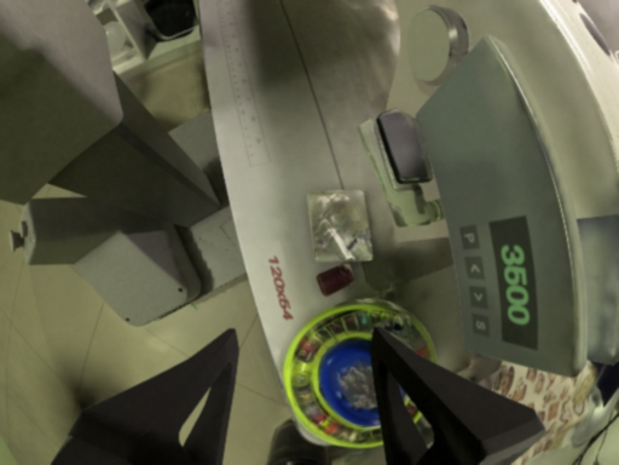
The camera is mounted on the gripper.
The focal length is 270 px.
- the small clear case @ (346, 219) grasp width: 5.3 cm
- closer: the neon green bobbin ring or the sewing machine dial: the sewing machine dial
- camera-nearest of the black rectangular block and the small clear case @ (346, 219): the black rectangular block
